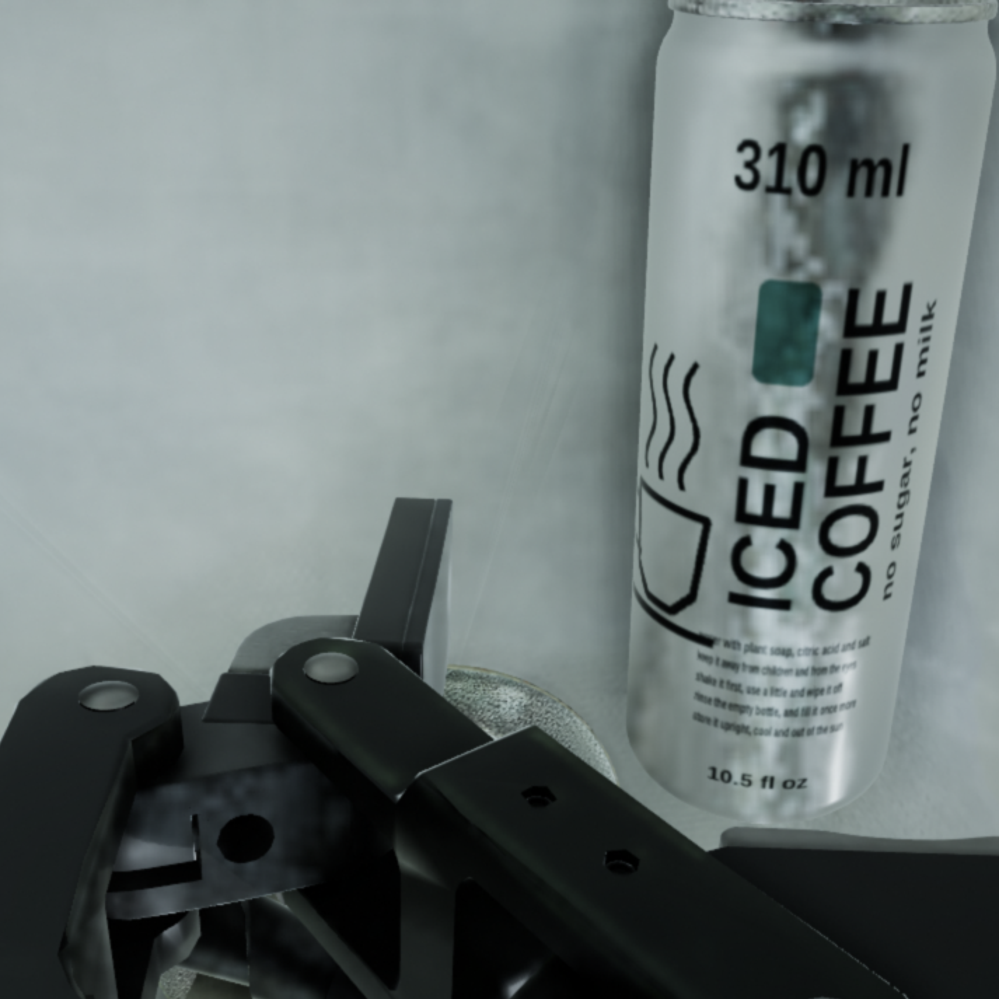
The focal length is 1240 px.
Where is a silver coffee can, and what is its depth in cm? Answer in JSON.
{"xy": [867, 257], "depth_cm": 20.0}
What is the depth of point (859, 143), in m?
0.19
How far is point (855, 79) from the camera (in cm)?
18.7
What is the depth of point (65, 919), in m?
0.08
